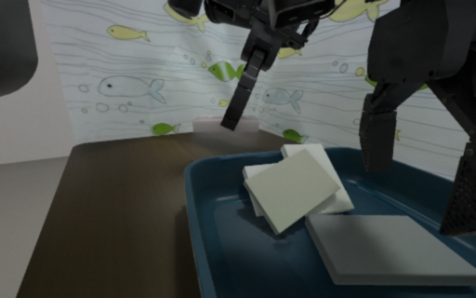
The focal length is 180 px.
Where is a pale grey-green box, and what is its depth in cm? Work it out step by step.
Position in the image: (276, 189)
Opposite edges: (276, 163), (308, 211)
Apparent size = √((308 - 276)² + (211 - 163)²) = 58 px
Actual size ≈ 7.6 cm
Depth = focal length · actual size / apparent size = 180 · 7.6 / 58 = 23.6 cm
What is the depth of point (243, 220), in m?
0.242
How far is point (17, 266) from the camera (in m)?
0.889
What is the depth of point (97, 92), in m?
0.477
